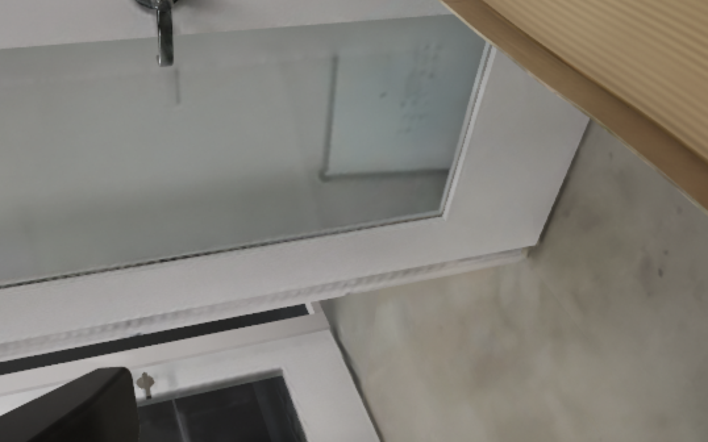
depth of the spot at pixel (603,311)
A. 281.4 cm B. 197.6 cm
B.

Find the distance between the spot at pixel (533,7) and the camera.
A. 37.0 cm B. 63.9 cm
A.

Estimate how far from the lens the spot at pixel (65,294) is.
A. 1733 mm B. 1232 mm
A.

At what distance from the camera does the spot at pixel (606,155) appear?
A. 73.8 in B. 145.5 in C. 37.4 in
A.

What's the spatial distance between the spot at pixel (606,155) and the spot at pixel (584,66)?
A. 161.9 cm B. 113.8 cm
A.

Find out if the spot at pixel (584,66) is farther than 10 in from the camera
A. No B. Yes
B.

